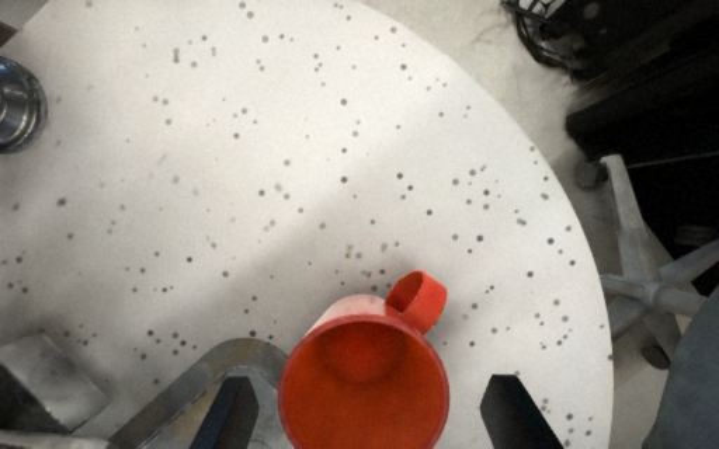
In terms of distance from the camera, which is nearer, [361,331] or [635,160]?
[361,331]

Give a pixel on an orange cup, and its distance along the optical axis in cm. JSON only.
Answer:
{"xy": [337, 369], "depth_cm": 11.8}

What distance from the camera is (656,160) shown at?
542mm

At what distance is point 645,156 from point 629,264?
0.834 feet

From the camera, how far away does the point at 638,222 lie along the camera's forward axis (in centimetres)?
54.3

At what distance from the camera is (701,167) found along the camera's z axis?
674mm

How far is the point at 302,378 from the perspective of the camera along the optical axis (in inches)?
3.75

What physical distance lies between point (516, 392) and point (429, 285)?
3.9cm

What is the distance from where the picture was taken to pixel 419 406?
9.2cm

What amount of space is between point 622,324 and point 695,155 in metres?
0.381

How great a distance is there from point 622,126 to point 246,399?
844 mm

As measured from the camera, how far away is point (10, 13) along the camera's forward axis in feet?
2.136

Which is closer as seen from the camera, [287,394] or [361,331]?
[287,394]

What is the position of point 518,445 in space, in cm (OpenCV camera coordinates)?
(4.4, 6.2, 6.6)

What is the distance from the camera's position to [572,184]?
0.677 m

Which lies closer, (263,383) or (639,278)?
(263,383)

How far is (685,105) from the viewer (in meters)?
0.440

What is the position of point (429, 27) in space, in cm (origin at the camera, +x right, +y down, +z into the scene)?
(19.2, -54.4, 65.7)
